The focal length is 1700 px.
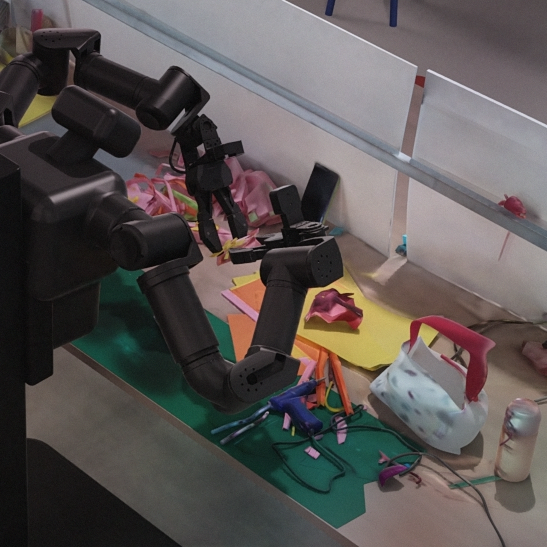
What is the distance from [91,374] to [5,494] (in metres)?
1.25

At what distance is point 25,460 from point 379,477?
2.271ft

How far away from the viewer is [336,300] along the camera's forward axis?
3.52 metres

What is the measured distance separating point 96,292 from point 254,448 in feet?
1.39

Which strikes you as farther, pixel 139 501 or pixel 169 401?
pixel 139 501

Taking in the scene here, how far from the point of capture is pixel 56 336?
317.3 cm

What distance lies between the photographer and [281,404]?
332.8 cm

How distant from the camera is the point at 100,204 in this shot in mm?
3022

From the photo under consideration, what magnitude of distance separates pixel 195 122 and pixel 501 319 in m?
0.78

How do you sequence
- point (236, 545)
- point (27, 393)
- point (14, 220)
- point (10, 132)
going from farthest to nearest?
point (27, 393) > point (236, 545) > point (10, 132) > point (14, 220)

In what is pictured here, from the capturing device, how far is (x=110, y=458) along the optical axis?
4.29 metres

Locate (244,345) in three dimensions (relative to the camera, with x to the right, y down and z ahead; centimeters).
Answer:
(-5.9, 14.9, 349.8)

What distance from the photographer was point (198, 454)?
4328mm

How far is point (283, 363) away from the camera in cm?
296.0

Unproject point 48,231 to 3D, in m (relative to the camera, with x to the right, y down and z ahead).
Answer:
(-0.394, -0.073, 2.979)

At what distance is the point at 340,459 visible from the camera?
3245 mm

